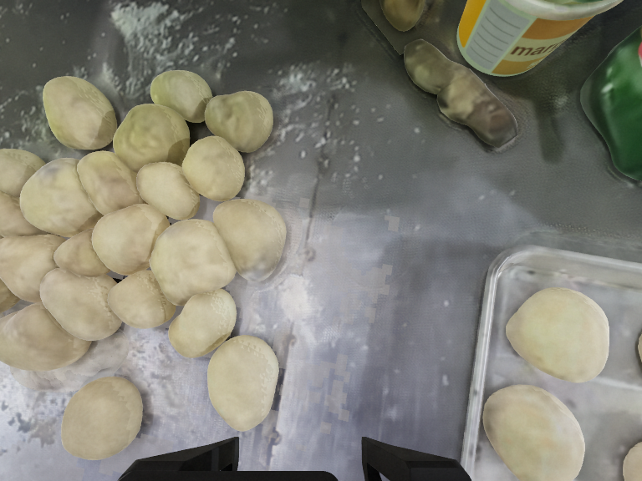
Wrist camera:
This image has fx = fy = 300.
Operator: In terms of depth, which comes first from the camera: pixel (555, 16) or pixel (141, 338)?
Robot: pixel (555, 16)
Operator: In terms of depth, which comes first from the camera: pixel (334, 59) or pixel (393, 377)?
Robot: pixel (393, 377)
Operator: Tell me how far into the scene pixel (223, 431) sits, measured from the camera. Answer in inches.
Robot: 11.0 in
